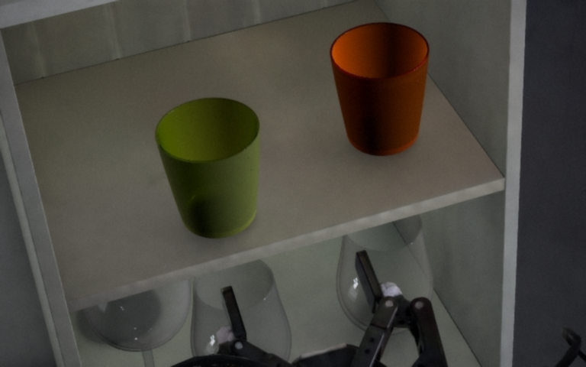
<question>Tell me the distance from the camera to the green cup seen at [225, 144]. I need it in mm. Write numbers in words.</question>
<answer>one thousand eighty-one millimetres</answer>
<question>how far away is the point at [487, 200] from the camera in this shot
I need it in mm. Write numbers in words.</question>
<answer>one thousand one hundred fifty millimetres</answer>
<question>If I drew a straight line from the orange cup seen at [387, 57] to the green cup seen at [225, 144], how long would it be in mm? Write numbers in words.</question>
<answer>one hundred fifty-six millimetres</answer>
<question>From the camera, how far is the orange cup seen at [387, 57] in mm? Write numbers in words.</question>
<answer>one thousand one hundred thirty-seven millimetres</answer>
